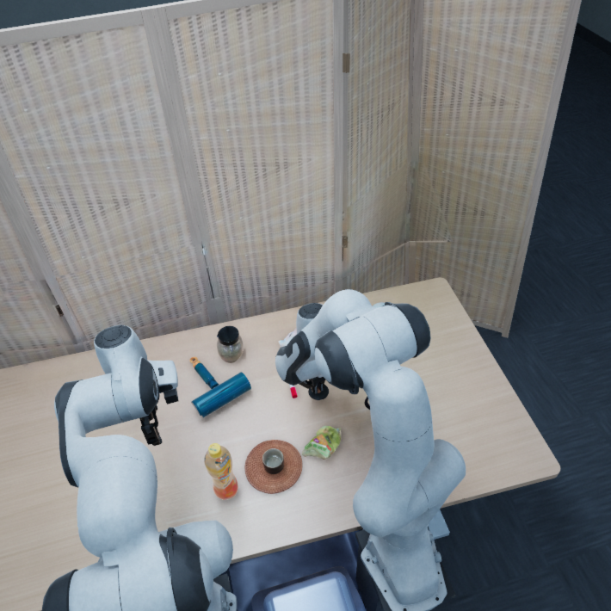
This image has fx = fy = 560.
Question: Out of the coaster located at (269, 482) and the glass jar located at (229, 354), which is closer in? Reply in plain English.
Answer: Looks like the coaster.

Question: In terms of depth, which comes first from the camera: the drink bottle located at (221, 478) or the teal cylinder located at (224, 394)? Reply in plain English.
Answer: That's the drink bottle.

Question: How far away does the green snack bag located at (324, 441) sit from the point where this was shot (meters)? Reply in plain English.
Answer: Close to 1.56 metres.

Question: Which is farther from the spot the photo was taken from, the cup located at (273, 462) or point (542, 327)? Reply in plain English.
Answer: Point (542, 327) sits farther back.

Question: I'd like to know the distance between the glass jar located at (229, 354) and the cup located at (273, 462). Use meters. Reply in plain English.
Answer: Close to 0.39 metres.

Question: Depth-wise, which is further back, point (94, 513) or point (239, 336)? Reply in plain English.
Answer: Point (239, 336) is further.

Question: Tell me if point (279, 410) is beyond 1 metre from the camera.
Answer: Yes

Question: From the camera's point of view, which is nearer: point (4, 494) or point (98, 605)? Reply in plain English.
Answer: Point (98, 605) sits closer.

